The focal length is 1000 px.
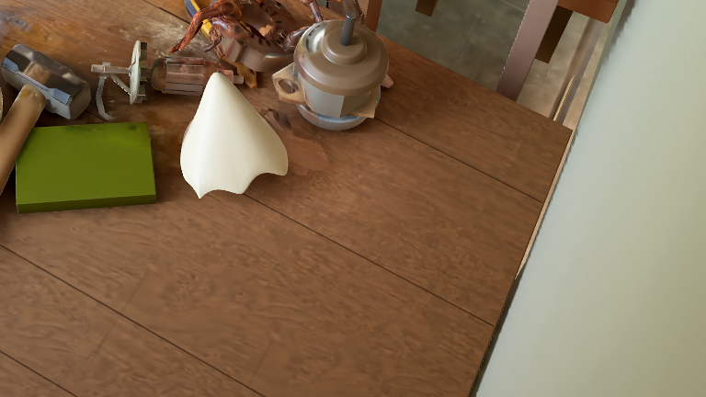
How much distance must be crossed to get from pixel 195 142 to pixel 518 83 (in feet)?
1.591

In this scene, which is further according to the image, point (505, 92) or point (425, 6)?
point (425, 6)

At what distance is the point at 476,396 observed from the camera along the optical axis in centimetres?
106.2

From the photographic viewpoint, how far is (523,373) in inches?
30.07

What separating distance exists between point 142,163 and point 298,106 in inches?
8.07

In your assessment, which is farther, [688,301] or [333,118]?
[333,118]

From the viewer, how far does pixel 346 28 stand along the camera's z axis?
3.783 ft

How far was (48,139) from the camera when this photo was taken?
1.146 m

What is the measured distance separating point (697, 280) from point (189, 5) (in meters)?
1.020

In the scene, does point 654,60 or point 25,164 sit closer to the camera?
point 654,60

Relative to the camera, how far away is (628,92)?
91.4 cm

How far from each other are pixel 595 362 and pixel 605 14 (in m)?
0.922

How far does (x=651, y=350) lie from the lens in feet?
1.317

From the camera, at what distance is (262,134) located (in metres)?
1.144

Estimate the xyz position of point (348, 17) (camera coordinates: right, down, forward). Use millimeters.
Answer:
(-5, -205, 1139)

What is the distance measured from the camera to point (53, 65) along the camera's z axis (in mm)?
1173

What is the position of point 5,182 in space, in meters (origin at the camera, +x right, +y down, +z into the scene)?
(-0.384, -0.018, 1.111)
